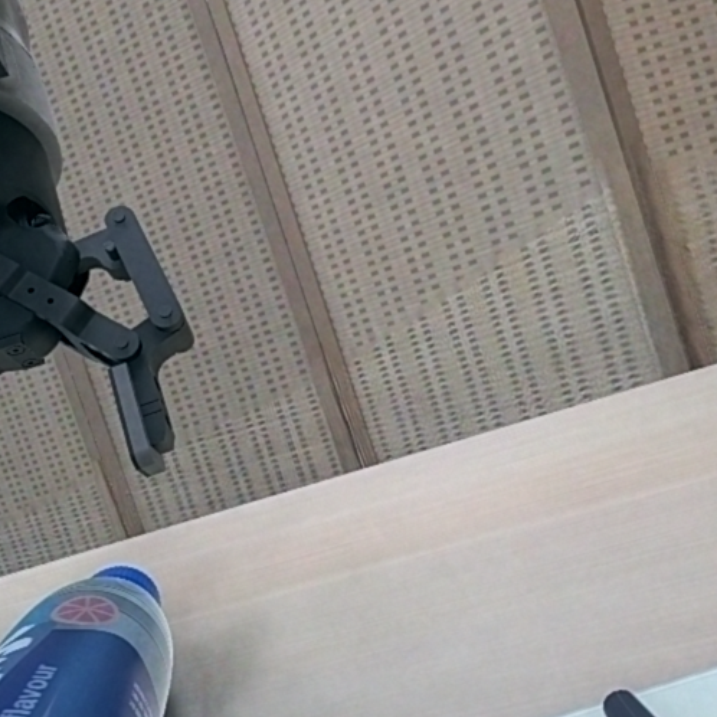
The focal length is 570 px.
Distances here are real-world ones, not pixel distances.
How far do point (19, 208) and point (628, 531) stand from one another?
0.930ft

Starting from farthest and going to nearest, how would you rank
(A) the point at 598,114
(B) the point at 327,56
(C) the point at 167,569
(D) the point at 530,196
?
1. (B) the point at 327,56
2. (D) the point at 530,196
3. (A) the point at 598,114
4. (C) the point at 167,569

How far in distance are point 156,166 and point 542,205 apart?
65.2 cm

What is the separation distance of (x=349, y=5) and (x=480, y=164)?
1.018 ft

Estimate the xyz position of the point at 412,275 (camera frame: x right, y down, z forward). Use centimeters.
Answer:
(8.0, -12.9, 90.3)

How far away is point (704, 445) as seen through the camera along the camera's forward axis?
1.029 feet

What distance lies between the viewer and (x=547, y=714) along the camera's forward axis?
0.539 feet

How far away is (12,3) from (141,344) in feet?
0.660

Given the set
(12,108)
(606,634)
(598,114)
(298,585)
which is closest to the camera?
(606,634)

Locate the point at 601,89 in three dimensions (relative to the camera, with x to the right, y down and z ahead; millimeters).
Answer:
(299, -336, 750)

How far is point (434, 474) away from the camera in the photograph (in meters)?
0.397

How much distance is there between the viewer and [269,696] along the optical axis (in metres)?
0.206

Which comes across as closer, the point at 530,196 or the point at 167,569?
the point at 167,569

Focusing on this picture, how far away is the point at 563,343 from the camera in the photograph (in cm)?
83.8

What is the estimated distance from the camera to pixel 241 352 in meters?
1.020

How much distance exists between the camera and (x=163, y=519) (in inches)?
43.19

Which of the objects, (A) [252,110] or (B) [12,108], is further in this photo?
(A) [252,110]

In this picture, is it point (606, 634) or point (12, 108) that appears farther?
point (12, 108)

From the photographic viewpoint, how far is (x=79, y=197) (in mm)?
1031

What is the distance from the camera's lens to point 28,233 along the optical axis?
0.704 ft

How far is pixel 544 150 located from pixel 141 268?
28.09 inches

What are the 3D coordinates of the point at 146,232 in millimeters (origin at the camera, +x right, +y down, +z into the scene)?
(-392, -231, 1018)

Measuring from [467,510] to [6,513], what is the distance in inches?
48.35
